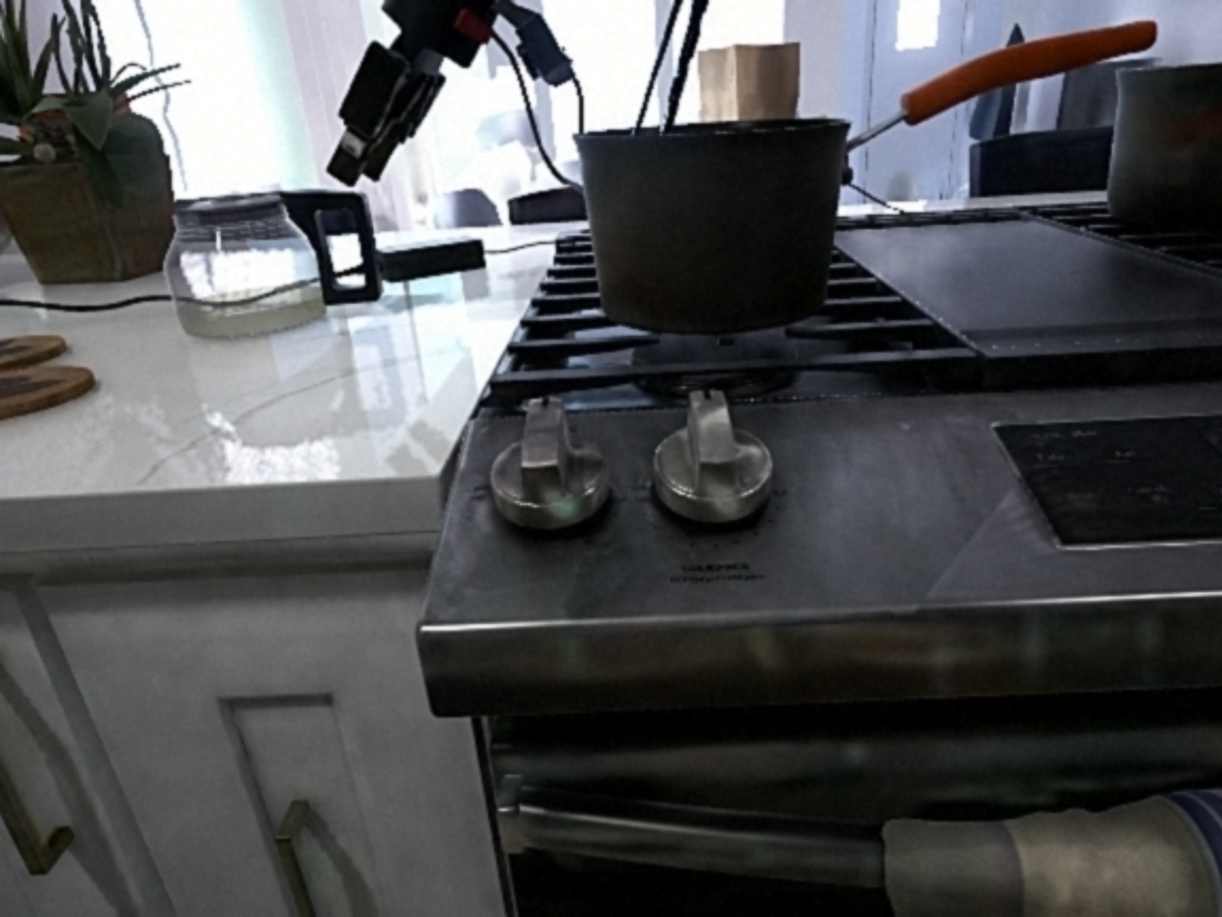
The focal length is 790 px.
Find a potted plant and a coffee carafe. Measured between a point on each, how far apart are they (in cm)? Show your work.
Potted plant: at (109, 240), depth ≈ 90.1 cm
Coffee carafe: at (281, 287), depth ≈ 63.2 cm
Offset in the image plane ≈ 33.9 cm
Depth offset = 90.1 - 63.2 = 26.9 cm
Total distance = √(offset in the image plane² + depth offset²) = √(33.9² + 26.9²) = 43.3 cm
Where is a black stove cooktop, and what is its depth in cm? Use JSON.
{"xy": [949, 364], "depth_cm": 40.5}
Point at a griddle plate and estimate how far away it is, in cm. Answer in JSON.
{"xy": [964, 264], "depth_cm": 62.5}
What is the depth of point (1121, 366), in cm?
40.0
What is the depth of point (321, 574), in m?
0.410
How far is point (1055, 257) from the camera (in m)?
0.628
